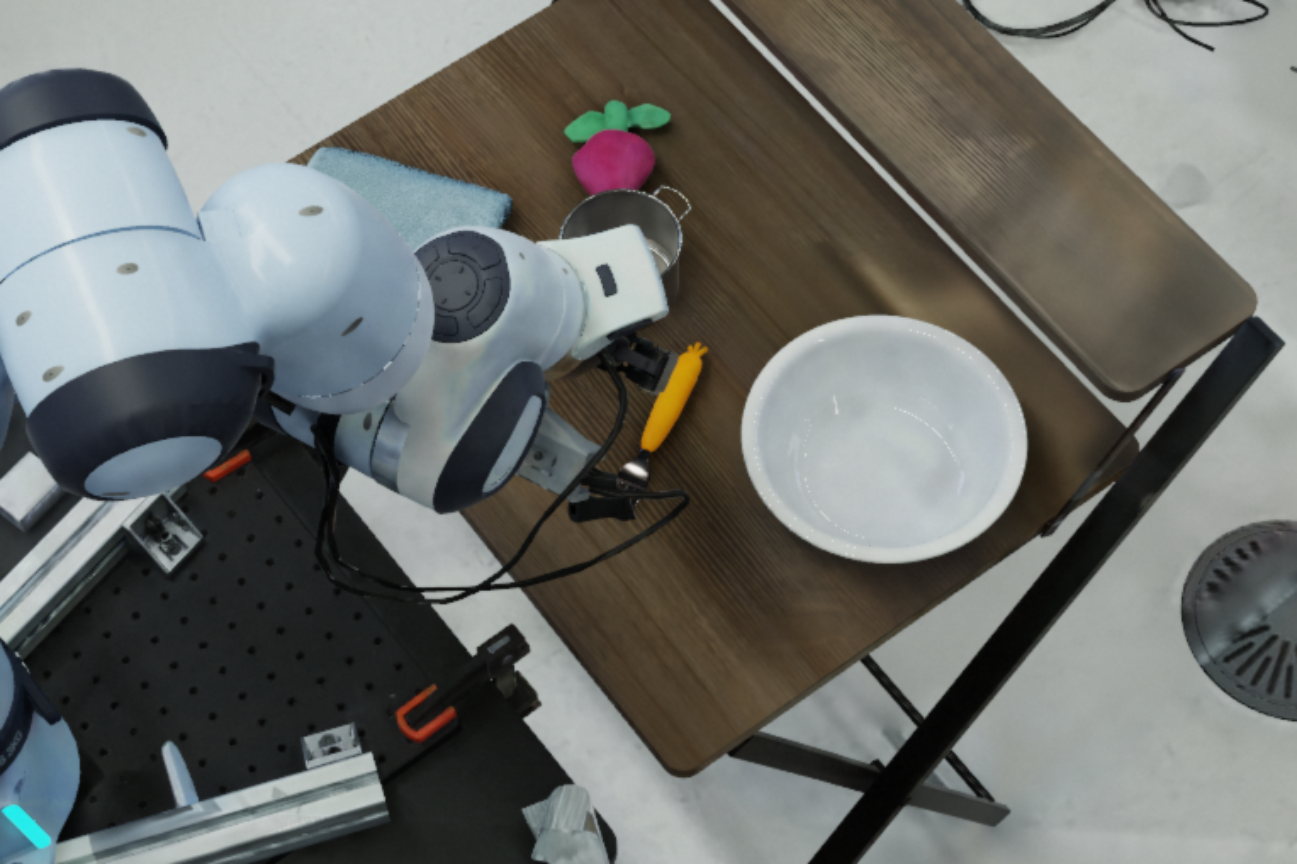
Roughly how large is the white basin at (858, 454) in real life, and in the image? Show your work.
Physical size: about 20.9 cm
Edges: (741, 439), (1026, 439)
Size in pixels = 1026 - 741 = 285 px
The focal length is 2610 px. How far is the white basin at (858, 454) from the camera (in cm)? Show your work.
Distance = focal length * physical size / size in pixels = 2610 * 20.9 / 285 = 191.4 cm
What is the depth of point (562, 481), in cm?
172.1
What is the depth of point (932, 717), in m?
2.14
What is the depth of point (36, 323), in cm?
123.4
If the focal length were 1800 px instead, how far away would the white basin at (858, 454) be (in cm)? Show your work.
Distance = focal length * physical size / size in pixels = 1800 * 20.9 / 285 = 132.0 cm
